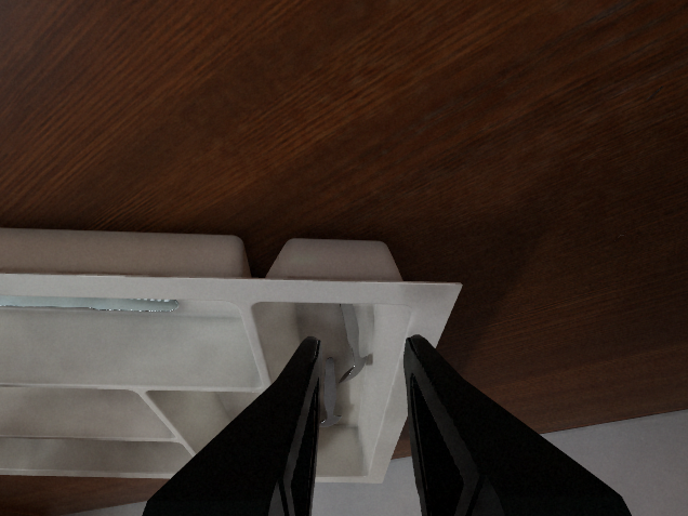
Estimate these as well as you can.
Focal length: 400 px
### what sideways move puts the gripper in line with the spot at pixel <497, 342>?
The lateral move that lines the hand up with the spot at pixel <497, 342> is 10.6 cm to the right.

### Please say if the spot at pixel <582, 426> is on the left or right of the tool.
The side of the gripper that the spot at pixel <582, 426> is on is the right.

### Which way is the spot at pixel <515, 20> from the fingertips, left or right, and how far?
Relative to the jaws, the side-to-side position of the spot at pixel <515, 20> is 5.2 cm to the right.

